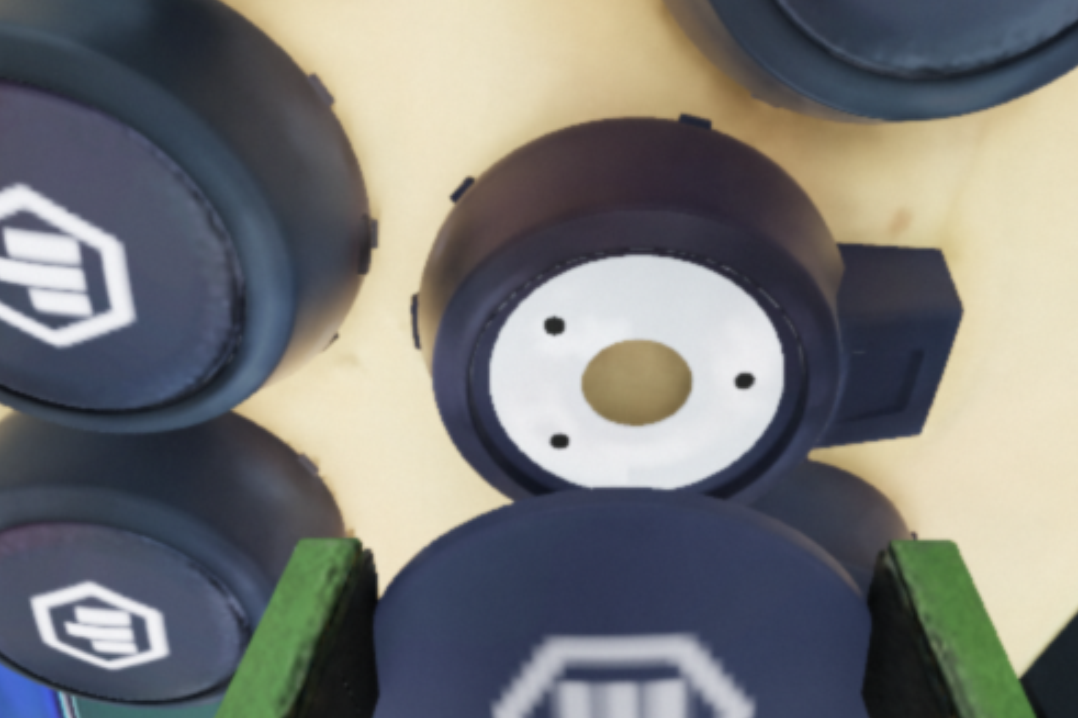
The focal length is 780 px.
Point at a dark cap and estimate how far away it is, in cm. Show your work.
Pixel: (571, 681)
Endpoints: (375, 655), (867, 655)
Span in the image = 867 - 375 = 492 px
Actual span ≈ 5.8 cm
Depth = focal length × actual span / span in the image = 780 × 5.8 / 492 = 9.2 cm
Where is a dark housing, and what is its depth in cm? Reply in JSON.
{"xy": [679, 231], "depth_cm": 13.5}
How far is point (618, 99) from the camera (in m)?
0.152
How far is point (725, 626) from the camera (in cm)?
8.8
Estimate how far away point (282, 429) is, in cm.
19.3
